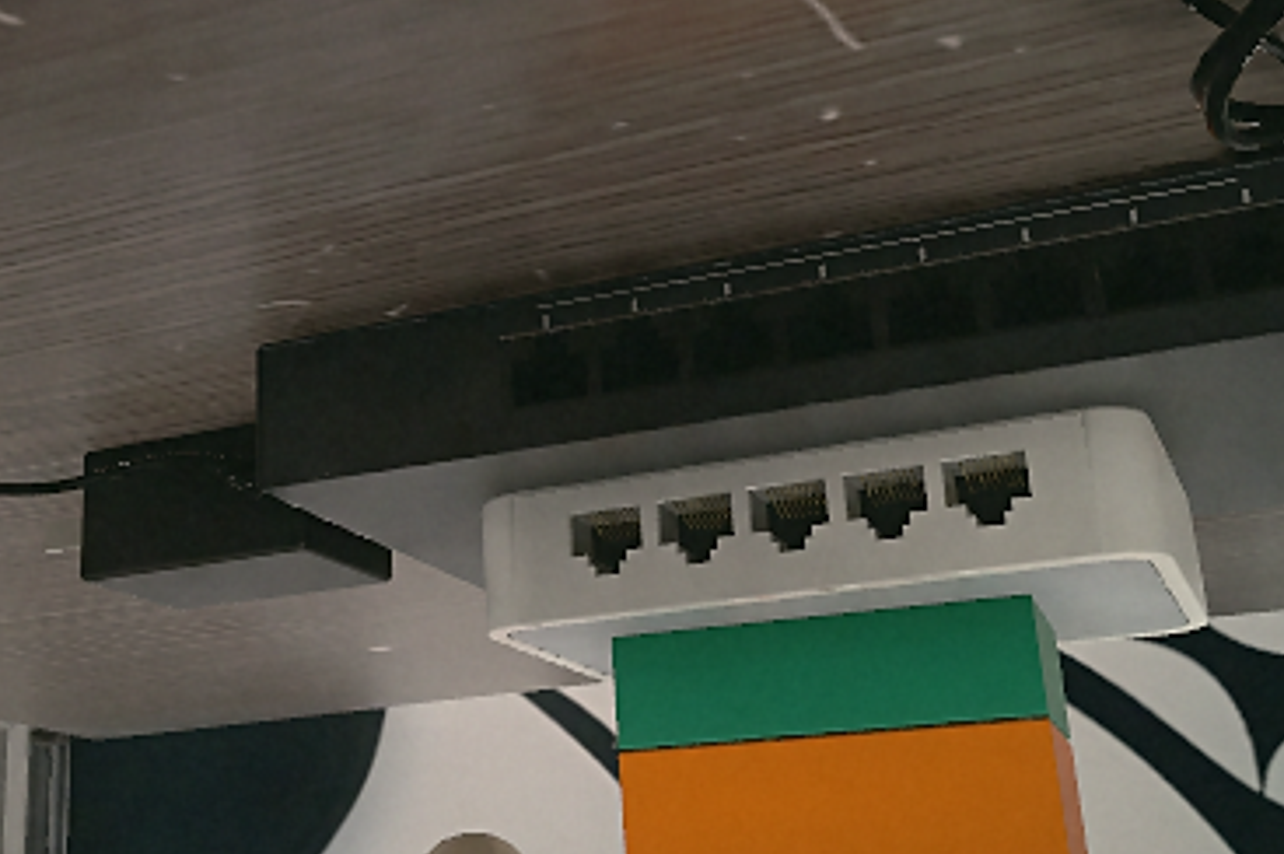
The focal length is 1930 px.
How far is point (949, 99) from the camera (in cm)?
24.0
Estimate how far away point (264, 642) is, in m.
0.562
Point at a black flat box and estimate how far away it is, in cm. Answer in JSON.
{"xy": [1026, 323], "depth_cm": 27.0}
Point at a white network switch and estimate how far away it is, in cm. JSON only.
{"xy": [855, 526], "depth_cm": 27.9}
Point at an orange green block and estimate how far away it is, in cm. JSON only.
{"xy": [743, 701], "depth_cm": 29.5}
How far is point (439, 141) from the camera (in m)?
0.247
